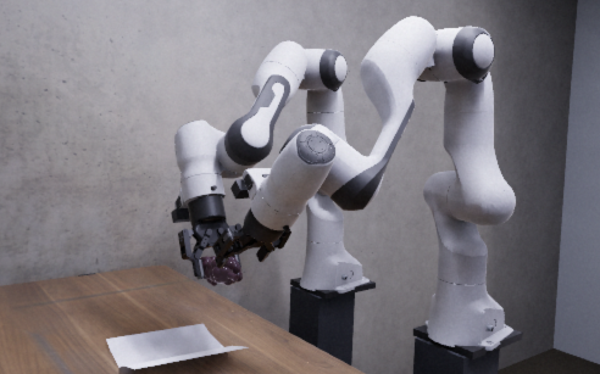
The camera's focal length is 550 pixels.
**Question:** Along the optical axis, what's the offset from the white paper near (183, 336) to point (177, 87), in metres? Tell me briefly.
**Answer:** 0.61 m.

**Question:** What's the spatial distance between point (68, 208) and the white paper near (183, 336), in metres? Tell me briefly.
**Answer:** Around 0.69 m.

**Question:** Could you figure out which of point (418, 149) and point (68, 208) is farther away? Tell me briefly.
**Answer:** Point (418, 149) is the farther one.

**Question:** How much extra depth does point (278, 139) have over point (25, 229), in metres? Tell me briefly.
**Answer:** I'd say 0.46 m.

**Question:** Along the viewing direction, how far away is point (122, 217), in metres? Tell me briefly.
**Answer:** The depth is 1.81 m.

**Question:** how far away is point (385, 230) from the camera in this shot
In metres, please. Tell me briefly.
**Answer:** It's roughly 2.49 m from the lens.

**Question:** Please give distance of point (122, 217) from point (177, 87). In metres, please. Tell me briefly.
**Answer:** Roughly 0.47 m in a straight line.

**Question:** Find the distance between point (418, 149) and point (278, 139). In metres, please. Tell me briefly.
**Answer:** Looks like 0.79 m.

